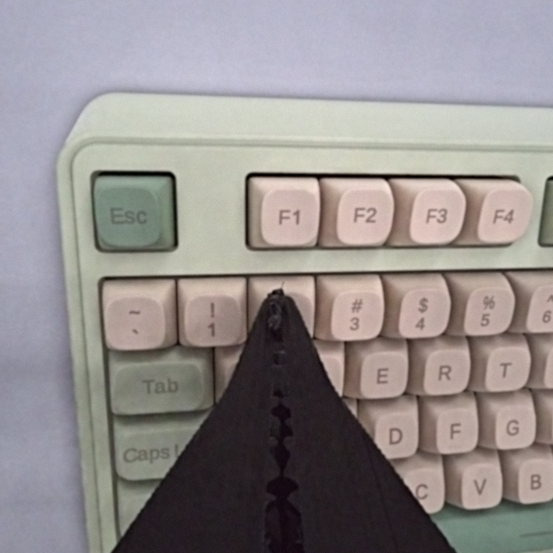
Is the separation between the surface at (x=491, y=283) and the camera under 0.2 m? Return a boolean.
True
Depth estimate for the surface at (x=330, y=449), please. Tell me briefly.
The surface at (x=330, y=449) sits about 0.056 m away.
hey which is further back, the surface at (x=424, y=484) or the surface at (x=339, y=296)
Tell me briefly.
The surface at (x=424, y=484) lies farther out.
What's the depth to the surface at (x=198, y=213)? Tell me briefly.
Roughly 0.110 m.
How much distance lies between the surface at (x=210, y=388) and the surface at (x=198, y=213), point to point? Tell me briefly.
Estimated: 0.048 m.
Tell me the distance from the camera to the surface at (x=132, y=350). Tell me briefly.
Roughly 0.117 m from the viewpoint.
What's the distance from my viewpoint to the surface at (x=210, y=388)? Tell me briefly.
Maybe 0.120 m.
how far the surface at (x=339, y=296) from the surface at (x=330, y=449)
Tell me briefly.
Looks like 0.059 m.
